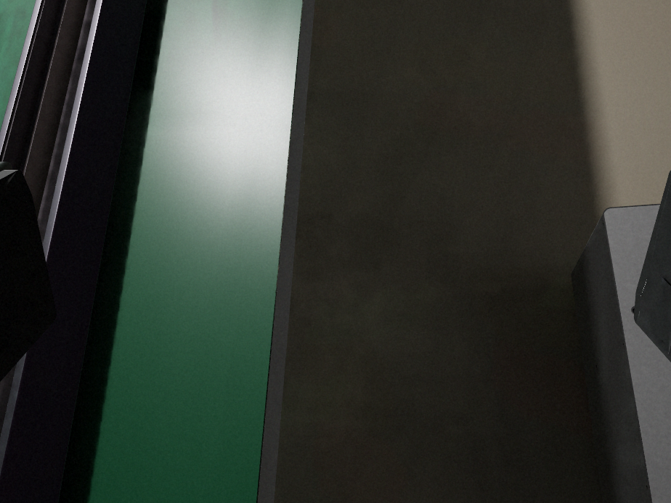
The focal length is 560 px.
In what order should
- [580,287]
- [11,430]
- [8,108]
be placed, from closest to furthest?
[11,430] → [8,108] → [580,287]

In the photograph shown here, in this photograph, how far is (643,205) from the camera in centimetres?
76.1

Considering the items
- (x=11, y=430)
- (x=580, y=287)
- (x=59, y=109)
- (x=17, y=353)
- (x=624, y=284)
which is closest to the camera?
(x=17, y=353)

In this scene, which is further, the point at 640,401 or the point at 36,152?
the point at 640,401

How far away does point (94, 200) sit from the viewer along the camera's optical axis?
353 millimetres

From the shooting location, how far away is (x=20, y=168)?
1.207ft

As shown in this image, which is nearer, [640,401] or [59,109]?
[59,109]

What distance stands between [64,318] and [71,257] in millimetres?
36

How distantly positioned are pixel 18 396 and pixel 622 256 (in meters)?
0.713

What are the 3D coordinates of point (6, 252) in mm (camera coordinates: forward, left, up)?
(73, 43, 0)

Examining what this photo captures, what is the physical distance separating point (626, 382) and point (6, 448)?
68.6 centimetres

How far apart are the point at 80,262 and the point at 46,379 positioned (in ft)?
0.236

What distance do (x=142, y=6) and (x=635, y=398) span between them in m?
0.678

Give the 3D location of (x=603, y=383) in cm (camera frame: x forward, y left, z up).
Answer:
(82.4, -39.1, -19.3)

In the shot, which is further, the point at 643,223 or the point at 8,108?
the point at 643,223

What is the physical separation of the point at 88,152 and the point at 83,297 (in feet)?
0.300

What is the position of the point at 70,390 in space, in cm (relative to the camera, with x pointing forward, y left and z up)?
(32.0, 15.2, -8.0)

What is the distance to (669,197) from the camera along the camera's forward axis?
0.247ft

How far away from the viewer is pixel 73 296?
0.328 meters

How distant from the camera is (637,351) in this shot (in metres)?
0.701

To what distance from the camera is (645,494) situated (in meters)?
0.659

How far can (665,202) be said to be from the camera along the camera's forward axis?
7.7 centimetres

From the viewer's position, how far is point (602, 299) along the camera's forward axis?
0.801m
